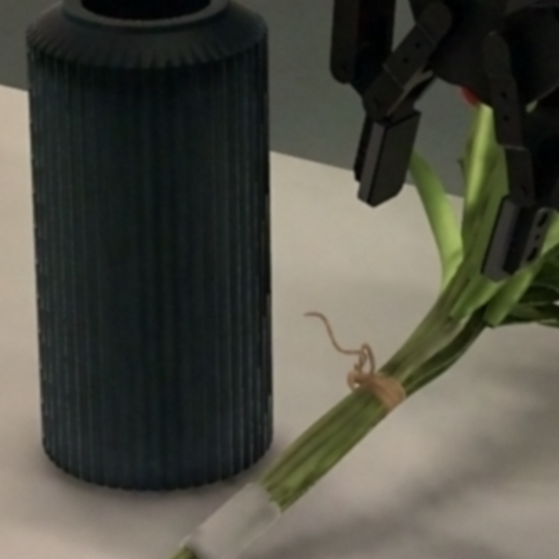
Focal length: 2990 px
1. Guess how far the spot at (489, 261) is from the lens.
112.9 centimeters.
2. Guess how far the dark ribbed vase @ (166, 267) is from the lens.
117.2 centimeters.
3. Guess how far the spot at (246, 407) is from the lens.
121.6 centimeters.
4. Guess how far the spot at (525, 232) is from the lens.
111.8 centimeters.
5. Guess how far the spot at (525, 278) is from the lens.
121.1 centimeters.
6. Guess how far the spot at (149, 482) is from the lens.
121.0 centimeters.
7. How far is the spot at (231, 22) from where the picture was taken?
116.6 centimeters.
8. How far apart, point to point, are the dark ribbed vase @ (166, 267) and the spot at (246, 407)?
7.8 centimeters.
